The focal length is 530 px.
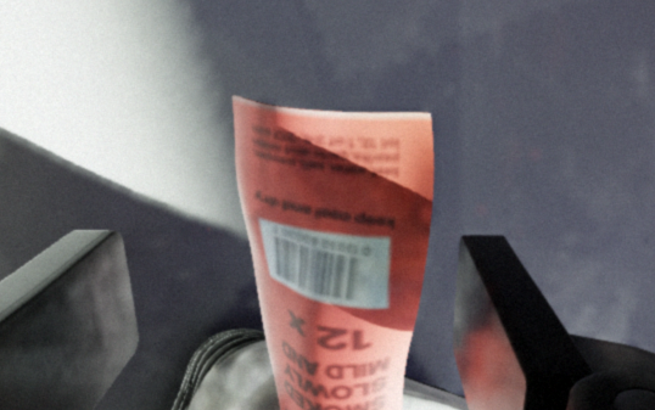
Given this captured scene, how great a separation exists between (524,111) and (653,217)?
107 millimetres

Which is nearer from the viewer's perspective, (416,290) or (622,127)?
(416,290)

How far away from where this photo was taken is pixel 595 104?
0.248 metres

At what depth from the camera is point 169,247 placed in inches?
7.21

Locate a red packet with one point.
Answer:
[319, 223]

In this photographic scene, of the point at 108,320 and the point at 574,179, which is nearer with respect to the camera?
the point at 108,320

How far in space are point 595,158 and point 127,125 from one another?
8.26 inches

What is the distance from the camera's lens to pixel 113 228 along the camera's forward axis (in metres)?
0.176

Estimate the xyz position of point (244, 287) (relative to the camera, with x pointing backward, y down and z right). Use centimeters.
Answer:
(-19.4, 3.0, -3.0)

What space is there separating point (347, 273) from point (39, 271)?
4.1 cm

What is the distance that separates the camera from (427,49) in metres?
0.211

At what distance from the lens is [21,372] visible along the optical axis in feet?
0.202

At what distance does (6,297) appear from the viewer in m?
0.064

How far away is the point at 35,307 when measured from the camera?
0.211 feet

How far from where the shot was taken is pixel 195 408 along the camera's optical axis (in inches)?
5.20

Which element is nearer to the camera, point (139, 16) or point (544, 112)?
point (139, 16)

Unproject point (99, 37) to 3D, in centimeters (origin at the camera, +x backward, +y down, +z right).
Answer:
(-16.9, -5.1, -6.9)
